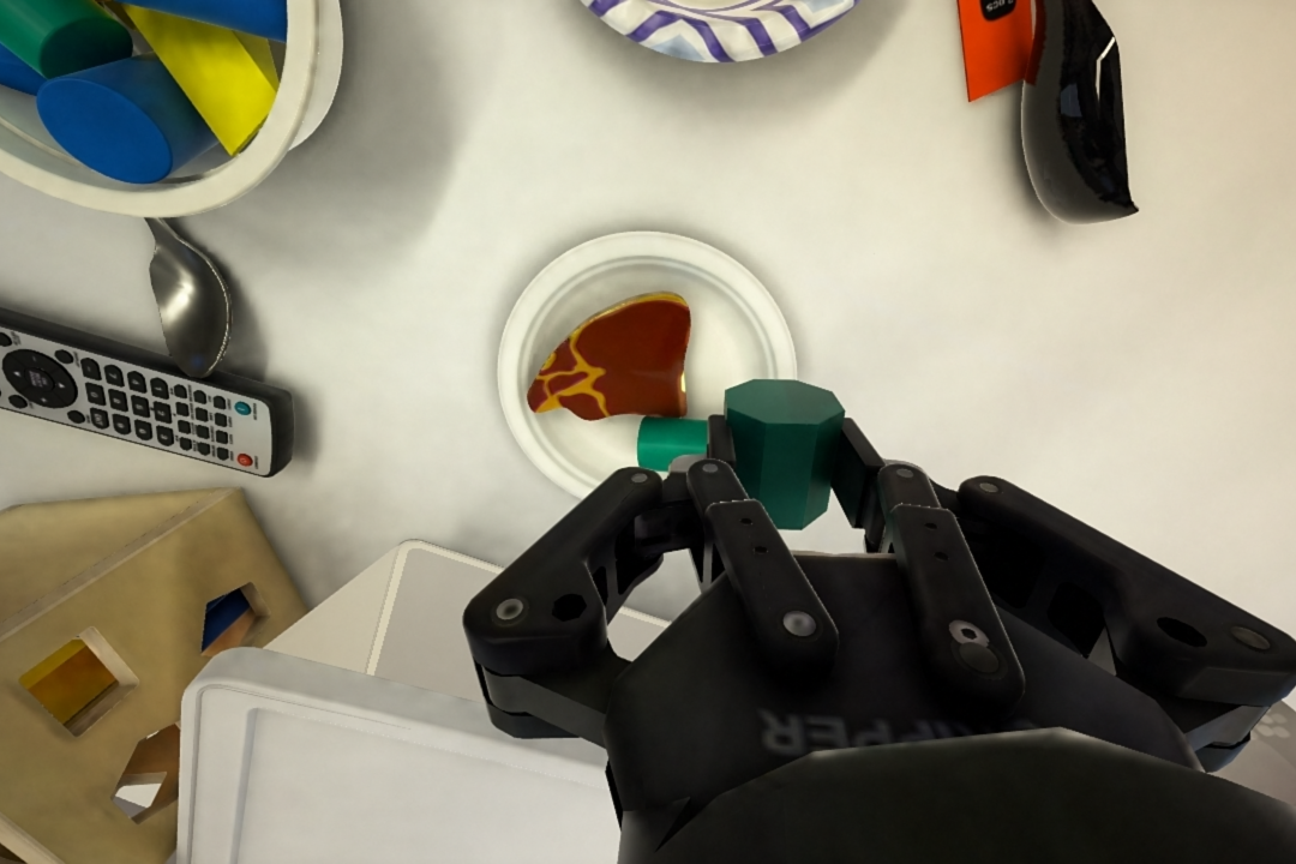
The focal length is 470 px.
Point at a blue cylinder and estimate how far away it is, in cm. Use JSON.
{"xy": [113, 117], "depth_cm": 14.5}
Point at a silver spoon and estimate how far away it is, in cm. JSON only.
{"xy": [189, 283], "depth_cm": 22.7}
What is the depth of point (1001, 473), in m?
0.28
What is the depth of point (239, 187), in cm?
15.9
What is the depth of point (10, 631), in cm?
18.2
